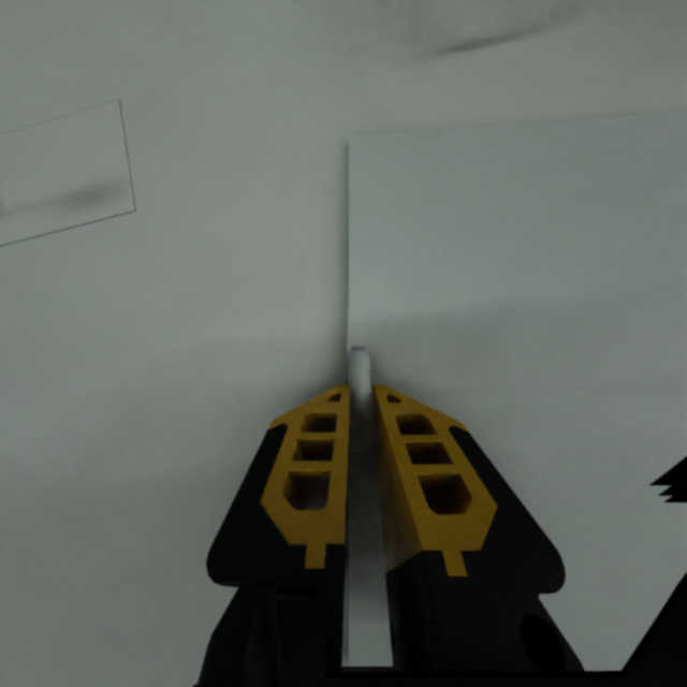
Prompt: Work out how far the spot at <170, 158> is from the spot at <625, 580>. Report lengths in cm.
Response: That's roughly 28.4cm.

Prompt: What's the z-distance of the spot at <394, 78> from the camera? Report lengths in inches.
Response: About 4.6in.

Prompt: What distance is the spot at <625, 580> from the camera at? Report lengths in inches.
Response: Depth: 3.8in.

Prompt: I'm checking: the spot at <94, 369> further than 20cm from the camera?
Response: no

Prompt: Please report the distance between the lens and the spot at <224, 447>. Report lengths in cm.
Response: Depth: 11.7cm.

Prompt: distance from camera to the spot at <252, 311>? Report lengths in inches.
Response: Around 4.7in.

